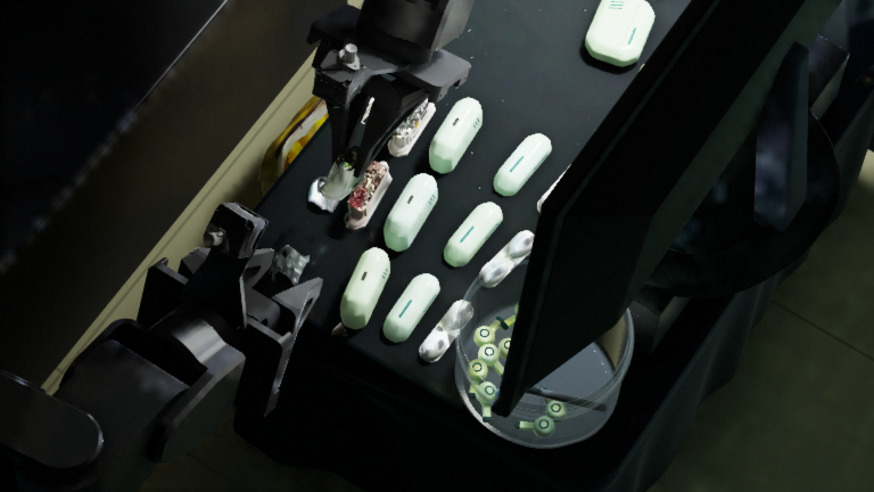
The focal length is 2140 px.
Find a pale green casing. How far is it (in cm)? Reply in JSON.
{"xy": [394, 324], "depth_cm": 156.3}
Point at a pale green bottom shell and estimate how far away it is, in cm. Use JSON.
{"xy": [370, 280], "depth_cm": 156.1}
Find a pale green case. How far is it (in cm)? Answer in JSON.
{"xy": [618, 22], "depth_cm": 167.0}
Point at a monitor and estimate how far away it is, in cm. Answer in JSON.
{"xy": [691, 149], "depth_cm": 123.5}
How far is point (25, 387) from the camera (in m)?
1.216
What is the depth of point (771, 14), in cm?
125.7
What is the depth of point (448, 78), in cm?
146.3
